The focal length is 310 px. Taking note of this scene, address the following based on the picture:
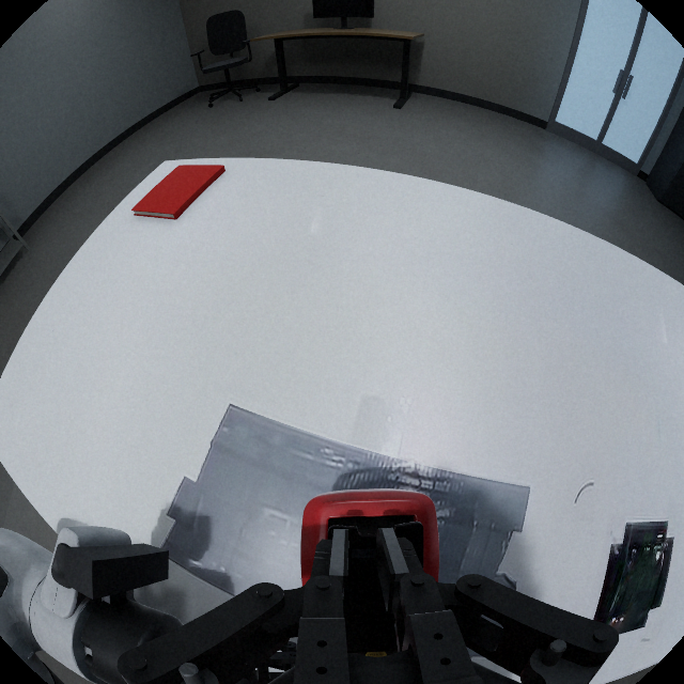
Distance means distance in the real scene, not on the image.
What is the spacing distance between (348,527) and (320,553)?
0.03 metres

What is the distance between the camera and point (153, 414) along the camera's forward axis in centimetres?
27.9

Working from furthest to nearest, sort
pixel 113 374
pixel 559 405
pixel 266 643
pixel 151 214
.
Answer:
1. pixel 151 214
2. pixel 113 374
3. pixel 559 405
4. pixel 266 643

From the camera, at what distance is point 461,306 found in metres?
0.33

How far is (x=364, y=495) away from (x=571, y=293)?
0.39 m

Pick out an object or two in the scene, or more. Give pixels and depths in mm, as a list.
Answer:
- red notebook [168,204]: 435 mm

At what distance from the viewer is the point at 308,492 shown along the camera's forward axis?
24.5 cm

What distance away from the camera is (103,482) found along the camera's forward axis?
24.0 cm

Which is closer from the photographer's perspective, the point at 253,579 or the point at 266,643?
the point at 266,643

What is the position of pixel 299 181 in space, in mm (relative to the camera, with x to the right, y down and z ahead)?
(-70, -265, 462)

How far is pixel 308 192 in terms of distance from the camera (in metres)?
0.44

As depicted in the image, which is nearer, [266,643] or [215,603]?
[266,643]

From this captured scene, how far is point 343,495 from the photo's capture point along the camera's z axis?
161 mm

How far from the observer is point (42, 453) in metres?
0.25

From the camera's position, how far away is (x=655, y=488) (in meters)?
0.21

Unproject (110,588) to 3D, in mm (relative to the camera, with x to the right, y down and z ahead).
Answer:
(-136, 144, 104)

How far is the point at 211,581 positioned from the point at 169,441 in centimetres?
14.2

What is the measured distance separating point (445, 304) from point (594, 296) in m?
0.25
